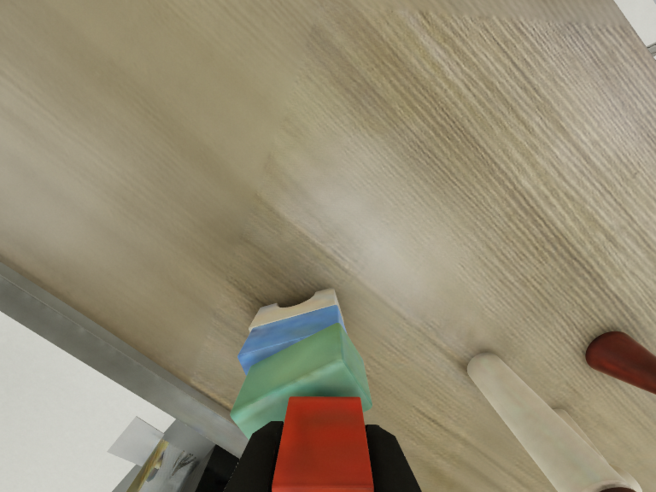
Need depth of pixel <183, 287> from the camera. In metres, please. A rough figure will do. 0.18 m
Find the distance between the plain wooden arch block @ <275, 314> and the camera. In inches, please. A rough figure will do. 6 in
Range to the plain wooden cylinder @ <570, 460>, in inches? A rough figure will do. 5 in
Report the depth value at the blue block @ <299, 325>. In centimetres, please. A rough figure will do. 14 cm
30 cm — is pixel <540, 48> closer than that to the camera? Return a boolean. true
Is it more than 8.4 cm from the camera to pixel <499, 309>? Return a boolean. true
